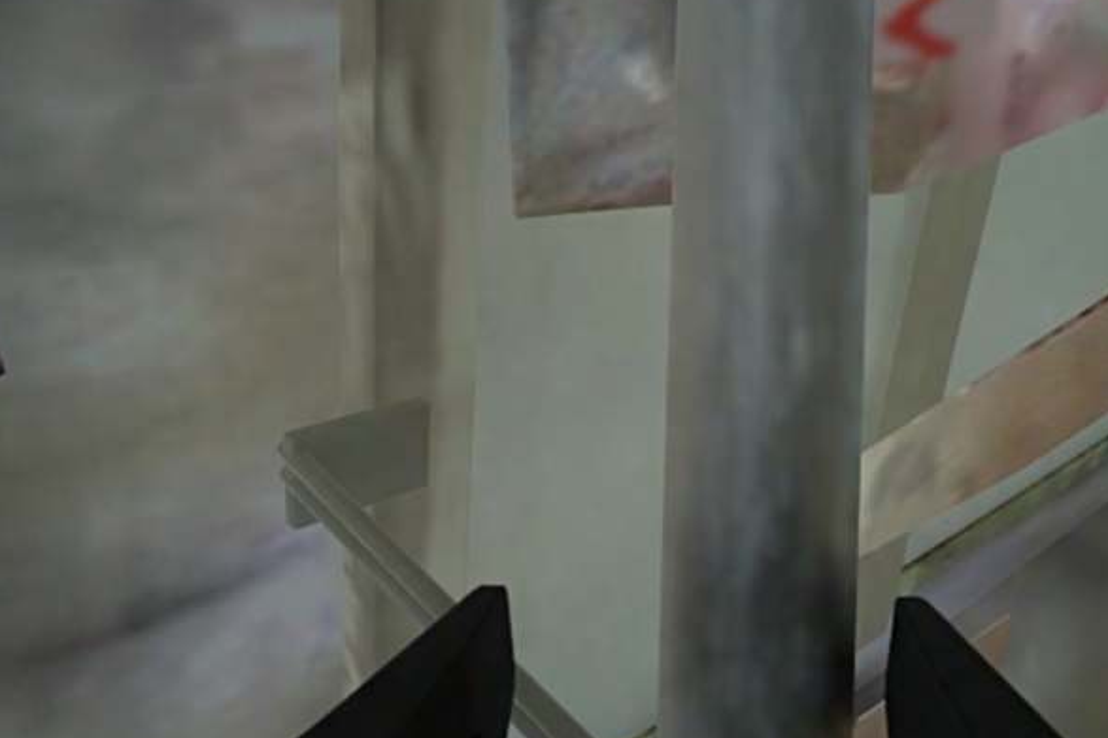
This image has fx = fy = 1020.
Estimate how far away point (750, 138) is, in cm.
9.1
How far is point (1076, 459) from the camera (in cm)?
73.6
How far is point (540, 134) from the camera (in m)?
0.149
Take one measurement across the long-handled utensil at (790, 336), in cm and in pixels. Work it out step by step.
Physical span ≈ 1.9 cm
Edge pixels: (668, 333), (864, 338)
Span in pixels = √((864 − 668)² + (338 − 333)²) = 196 px
